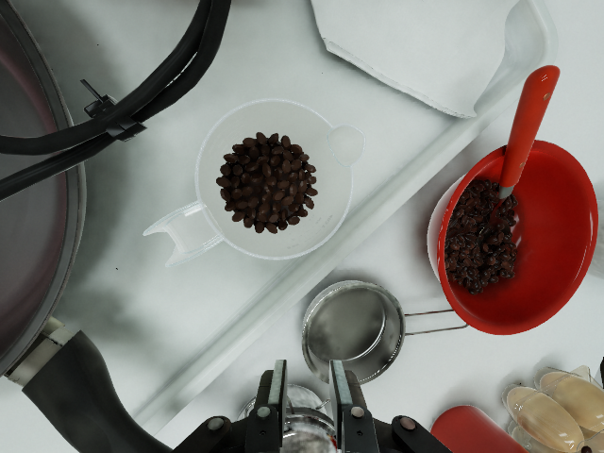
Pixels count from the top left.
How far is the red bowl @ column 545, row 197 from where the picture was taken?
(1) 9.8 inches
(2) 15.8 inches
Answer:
1
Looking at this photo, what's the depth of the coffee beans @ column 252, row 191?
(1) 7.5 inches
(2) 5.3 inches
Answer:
1
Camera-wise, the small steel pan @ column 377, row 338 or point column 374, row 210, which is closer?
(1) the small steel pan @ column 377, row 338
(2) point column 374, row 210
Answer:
2
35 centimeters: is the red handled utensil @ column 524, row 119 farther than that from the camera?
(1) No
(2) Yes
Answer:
1
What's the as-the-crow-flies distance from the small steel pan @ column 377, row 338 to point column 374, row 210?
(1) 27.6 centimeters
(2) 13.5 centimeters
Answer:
2
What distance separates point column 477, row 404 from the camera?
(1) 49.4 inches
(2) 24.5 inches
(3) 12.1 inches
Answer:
3
